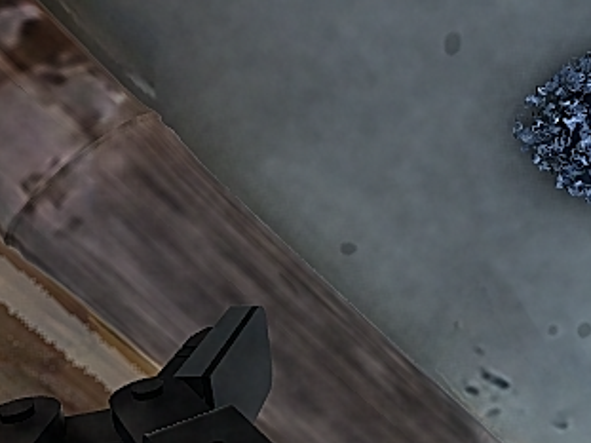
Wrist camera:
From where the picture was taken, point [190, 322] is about 26 centimetres away.
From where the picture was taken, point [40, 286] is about 31 centimetres away.
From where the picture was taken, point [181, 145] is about 29 centimetres away.
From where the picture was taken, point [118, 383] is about 30 centimetres away.
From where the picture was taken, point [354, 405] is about 26 centimetres away.
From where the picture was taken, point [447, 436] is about 27 centimetres away.
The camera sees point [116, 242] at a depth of 26 centimetres.
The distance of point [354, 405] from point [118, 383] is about 11 centimetres.
